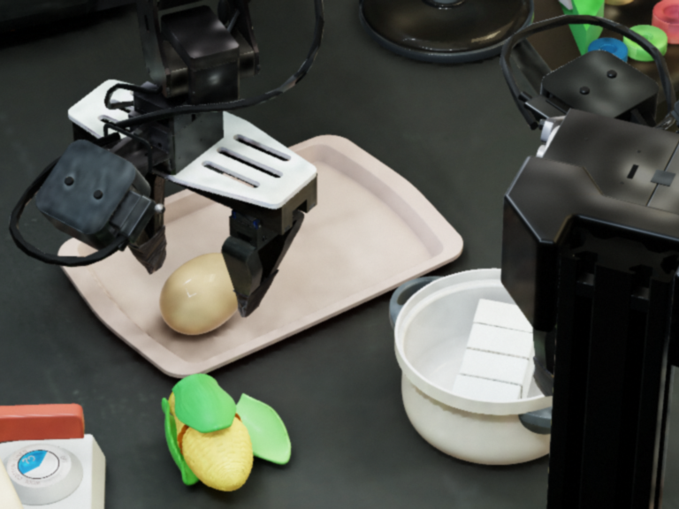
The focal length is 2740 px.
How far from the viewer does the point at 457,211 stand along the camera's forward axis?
1.729m

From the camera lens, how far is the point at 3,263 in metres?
1.691

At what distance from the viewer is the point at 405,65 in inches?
72.93

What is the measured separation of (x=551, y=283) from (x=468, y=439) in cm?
57.2

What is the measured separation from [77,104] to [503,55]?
0.963 feet

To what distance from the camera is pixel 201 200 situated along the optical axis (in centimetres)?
172.6

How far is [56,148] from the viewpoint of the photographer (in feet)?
5.846

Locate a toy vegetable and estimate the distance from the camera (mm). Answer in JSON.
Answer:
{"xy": [206, 456], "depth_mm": 1507}

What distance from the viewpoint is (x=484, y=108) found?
5.953 feet

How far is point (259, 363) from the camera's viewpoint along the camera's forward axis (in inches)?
63.69

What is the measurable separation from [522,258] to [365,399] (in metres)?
0.625

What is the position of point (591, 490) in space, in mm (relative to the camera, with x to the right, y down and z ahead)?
(94, 88, 1024)

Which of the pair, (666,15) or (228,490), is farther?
(666,15)

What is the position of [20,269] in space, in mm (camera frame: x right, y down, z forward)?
(-196, 10, 1686)

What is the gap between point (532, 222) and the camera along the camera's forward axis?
964 millimetres

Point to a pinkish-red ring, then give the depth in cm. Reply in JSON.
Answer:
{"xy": [672, 21], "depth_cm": 219.8}

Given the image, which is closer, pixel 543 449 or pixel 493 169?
pixel 543 449

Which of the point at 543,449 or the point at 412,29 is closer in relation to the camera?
the point at 543,449

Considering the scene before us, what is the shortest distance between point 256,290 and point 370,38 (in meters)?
0.343
